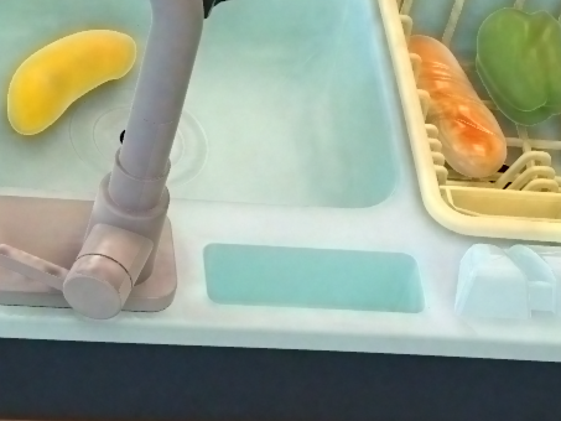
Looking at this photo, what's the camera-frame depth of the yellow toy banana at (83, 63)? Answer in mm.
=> 1112 mm.
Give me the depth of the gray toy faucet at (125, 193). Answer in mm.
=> 941 mm.
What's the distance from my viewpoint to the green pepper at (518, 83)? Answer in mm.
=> 1143 mm.
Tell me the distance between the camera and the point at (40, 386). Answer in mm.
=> 1007 mm.
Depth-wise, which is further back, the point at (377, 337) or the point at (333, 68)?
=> The point at (333, 68).
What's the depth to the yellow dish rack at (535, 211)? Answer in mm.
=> 1078 mm.
